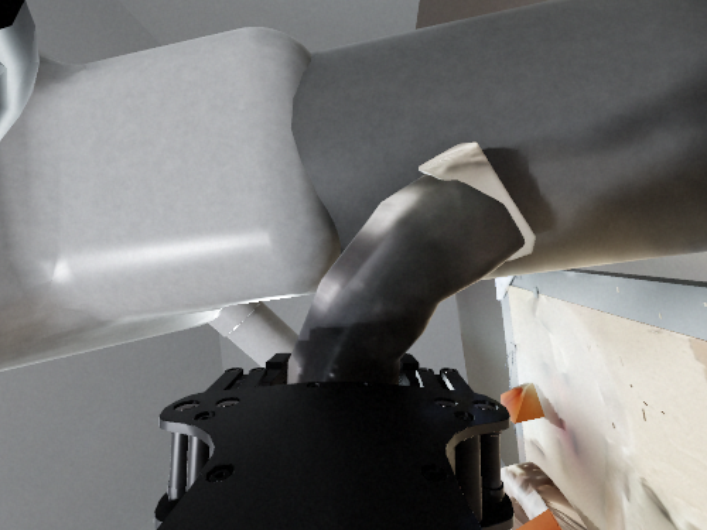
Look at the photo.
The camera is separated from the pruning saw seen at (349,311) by 10.3 centimetres.
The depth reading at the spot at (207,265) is 12.8 centimetres.
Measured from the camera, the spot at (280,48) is 13.3 centimetres away.
